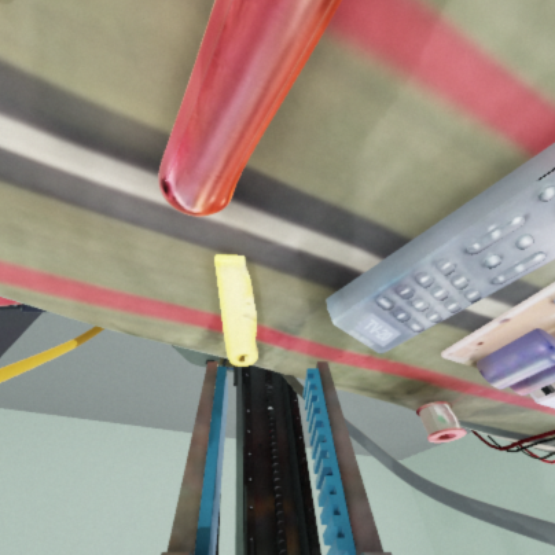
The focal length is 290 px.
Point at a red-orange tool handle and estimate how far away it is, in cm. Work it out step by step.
Position in the image: (228, 81)
Opposite edges: (203, 36), (292, 85)
Size in the image = sqrt((292 - 203)^2 + (85 - 36)^2) = 102 px
Real size ≈ 2.2 cm
Depth = focal length * real size / size in the image = 290 * 2.2 / 102 = 6.3 cm
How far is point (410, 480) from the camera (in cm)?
12.8
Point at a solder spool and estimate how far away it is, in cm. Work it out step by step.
Position in the image: (433, 419)
Opposite edges: (432, 402), (449, 440)
Size in the image = sqrt((449 - 432)^2 + (440 - 402)^2) = 42 px
Real size ≈ 3.3 cm
Depth = focal length * real size / size in the image = 290 * 3.3 / 42 = 22.8 cm
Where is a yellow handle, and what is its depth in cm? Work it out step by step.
Position in the image: (230, 285)
Opposite edges: (221, 311), (255, 307)
Size in the image = sqrt((255 - 221)^2 + (311 - 307)^2) = 34 px
Real size ≈ 1.7 cm
Depth = focal length * real size / size in the image = 290 * 1.7 / 34 = 14.5 cm
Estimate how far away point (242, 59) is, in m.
0.060
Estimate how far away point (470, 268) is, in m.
0.118
